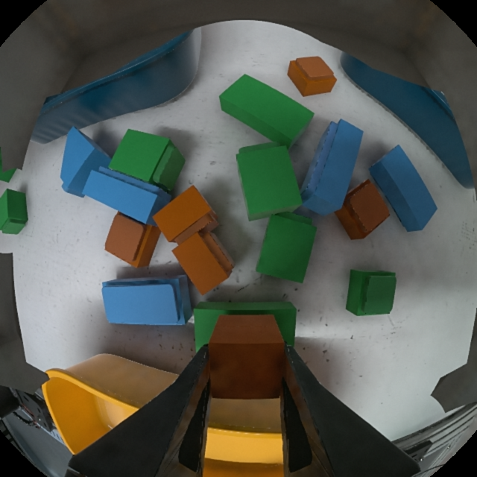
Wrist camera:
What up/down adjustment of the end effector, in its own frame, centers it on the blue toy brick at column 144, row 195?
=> 67 millimetres up.
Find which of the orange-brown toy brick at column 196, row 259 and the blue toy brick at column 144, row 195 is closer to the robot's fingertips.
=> The orange-brown toy brick.
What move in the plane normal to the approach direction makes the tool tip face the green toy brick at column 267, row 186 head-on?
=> 11 millimetres to the right, then 71 millimetres up.
